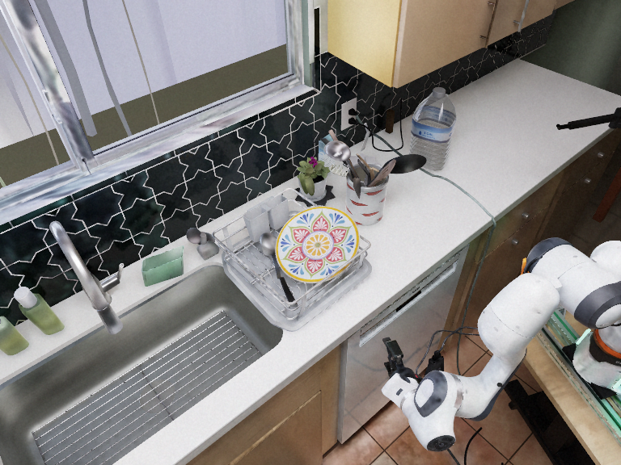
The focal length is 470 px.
What's the range from the camera to pixel (120, 257)? [centimetres] Return JSON. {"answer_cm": 147}
Determine the distance from the small potted plant at (314, 182) to pixel (204, 257). [centimetres] Return JSON. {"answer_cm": 47}
what's the real distance the metal dish drying rack at (263, 281) to the floral plate at (328, 229)
[centimetres] Return JSON. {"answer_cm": 29}
In terms of depth, which comes first from the camera: the large clear water bottle at (438, 130) or the floral plate at (328, 229)? Return JSON. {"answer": "floral plate"}
Camera-to-pixel (84, 425) range? [centimetres] Return JSON. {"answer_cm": 138}
What's the range from the camera to the small potted plant at (314, 182)? [centimetres] Return JSON. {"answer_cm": 166}
The metal dish drying rack at (263, 281) and pixel (496, 64): which is further from the camera? Return JSON. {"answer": "pixel (496, 64)"}
